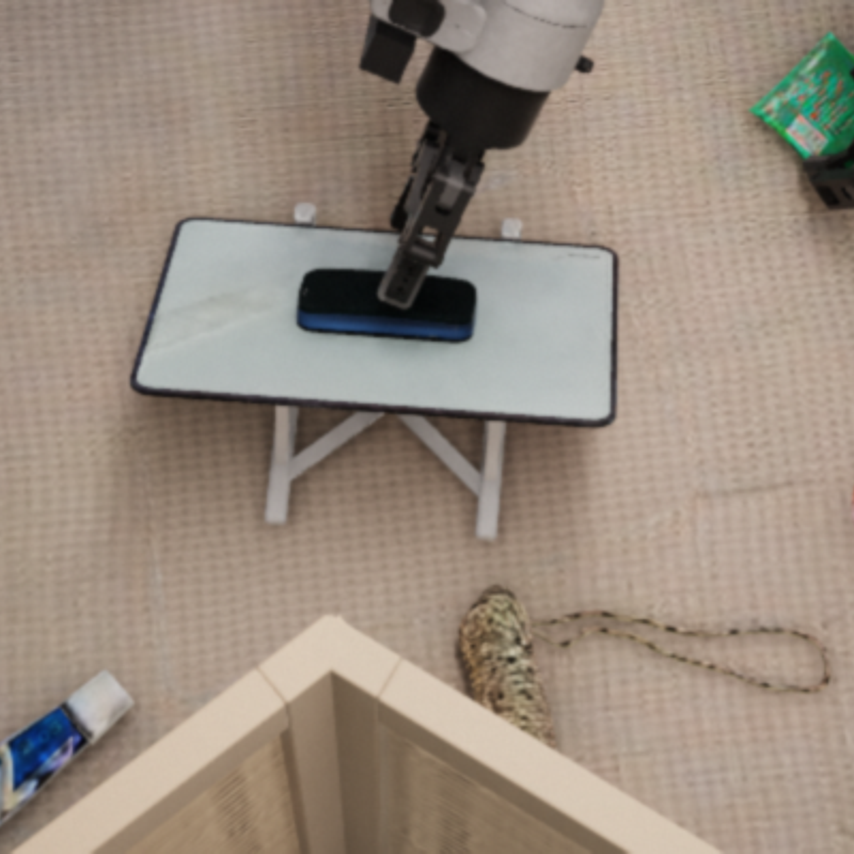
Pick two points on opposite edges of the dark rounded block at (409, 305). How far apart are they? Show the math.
True span ≈ 11.3 cm
Edges: (297, 297), (475, 311)
Span in the image = √((475 − 297)² + (311 − 297)²) = 179 px
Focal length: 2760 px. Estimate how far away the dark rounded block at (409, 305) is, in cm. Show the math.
Depth = focal length × true span / span in the image = 2760 × 11.3 / 179 = 174.2 cm
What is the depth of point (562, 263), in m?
1.83
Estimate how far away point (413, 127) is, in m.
1.91
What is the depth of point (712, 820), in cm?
176.2
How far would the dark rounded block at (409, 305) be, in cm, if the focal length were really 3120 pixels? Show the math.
Depth = focal length × true span / span in the image = 3120 × 11.3 / 179 = 197.0 cm
